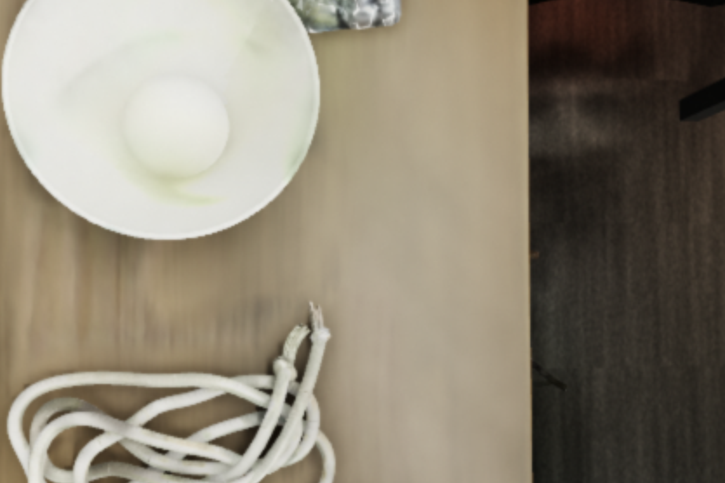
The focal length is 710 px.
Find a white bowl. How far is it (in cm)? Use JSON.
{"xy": [204, 117], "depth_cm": 33.4}
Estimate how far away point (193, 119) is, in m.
0.334
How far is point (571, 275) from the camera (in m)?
1.478
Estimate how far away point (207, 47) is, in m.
0.322
